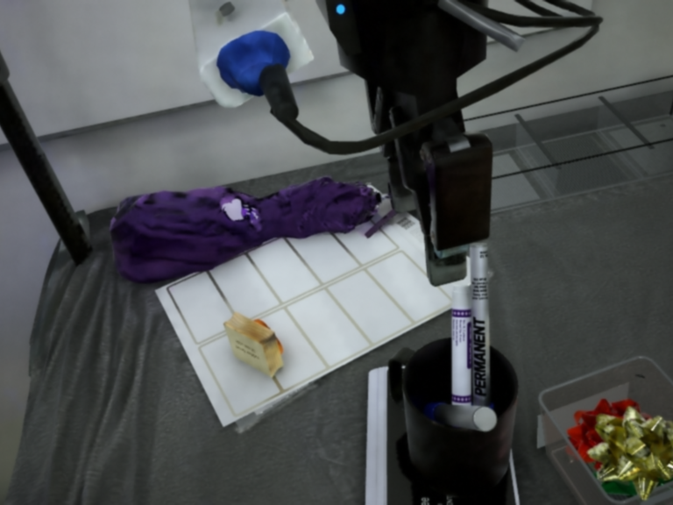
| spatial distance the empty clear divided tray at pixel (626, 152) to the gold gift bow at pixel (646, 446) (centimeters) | 41.7 |
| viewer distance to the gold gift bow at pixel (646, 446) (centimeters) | 46.8 |
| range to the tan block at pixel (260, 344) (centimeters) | 63.0 |
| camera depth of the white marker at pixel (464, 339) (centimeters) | 50.7 |
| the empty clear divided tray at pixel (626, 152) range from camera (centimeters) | 78.2 |
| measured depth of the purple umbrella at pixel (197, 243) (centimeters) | 75.5 |
